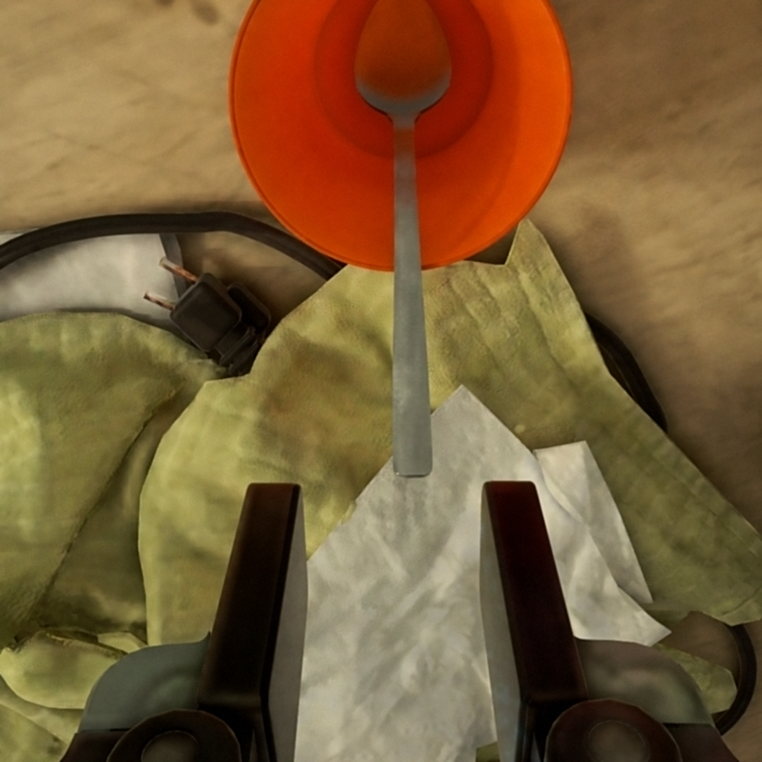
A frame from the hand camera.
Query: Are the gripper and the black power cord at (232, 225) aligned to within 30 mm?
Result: nope
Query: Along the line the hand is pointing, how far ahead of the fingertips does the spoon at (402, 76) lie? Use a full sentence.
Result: The forward offset of the spoon at (402, 76) from the gripper's fingertips along the approach axis is 16.5 cm.
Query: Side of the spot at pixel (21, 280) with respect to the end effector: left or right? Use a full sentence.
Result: For alignment with the spot at pixel (21, 280), the direction of travel is left.
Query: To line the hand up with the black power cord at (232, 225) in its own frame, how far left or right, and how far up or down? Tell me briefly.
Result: Shift 4.8 cm left and 2.1 cm down.
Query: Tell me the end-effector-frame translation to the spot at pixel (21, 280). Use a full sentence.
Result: Move the gripper 11.9 cm left, 4.0 cm down and 17.3 cm forward.
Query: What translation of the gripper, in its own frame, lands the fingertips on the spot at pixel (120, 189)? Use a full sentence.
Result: It's 8.6 cm left, 1.4 cm down and 18.7 cm forward in the gripper's frame.
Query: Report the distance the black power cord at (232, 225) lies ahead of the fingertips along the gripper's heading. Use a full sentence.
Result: Projected onto the approach axis, the distance from the fingertips to the black power cord at (232, 225) comes to 17.3 cm.
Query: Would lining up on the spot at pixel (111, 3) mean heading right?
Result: nope
